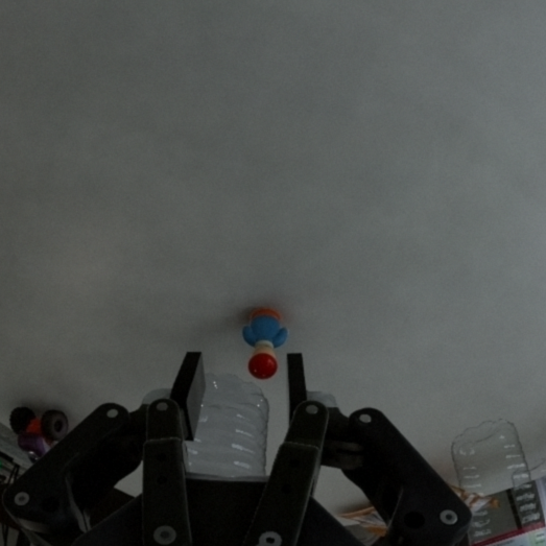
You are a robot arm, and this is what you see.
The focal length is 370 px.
Q: How far off is pixel (187, 143) from whoever took this picture? Roughly is fine.
A: 0.12 m.
Q: Say how far the water bottle near (502, 495) is from pixel (298, 45). Roughly is fine.
A: 0.30 m.
Q: How far from pixel (457, 312) is pixel (464, 168)? Roughly is fine.
A: 0.08 m.
Q: What's the range from the camera to the water bottle near (502, 495)? Roughly is fine.
A: 0.20 m.
Q: Would you say pixel (298, 45) lies more than 0.04 m from where the camera is? Return a boolean.
A: True
